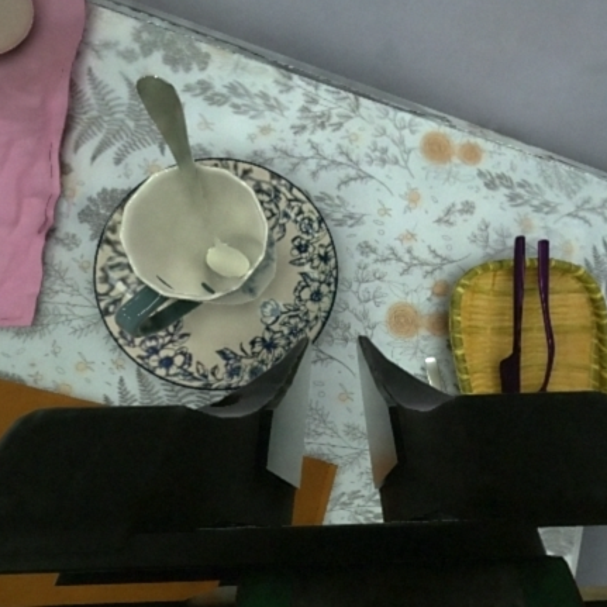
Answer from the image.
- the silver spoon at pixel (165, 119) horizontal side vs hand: Left.
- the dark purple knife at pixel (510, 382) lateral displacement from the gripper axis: Right 180mm.
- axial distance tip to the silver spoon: 82mm.
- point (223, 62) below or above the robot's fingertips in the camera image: Above.
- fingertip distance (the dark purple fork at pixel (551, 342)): 251mm.
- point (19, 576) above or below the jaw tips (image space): Below.
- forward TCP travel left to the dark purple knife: 34mm.
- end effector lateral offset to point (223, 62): Left 113mm.
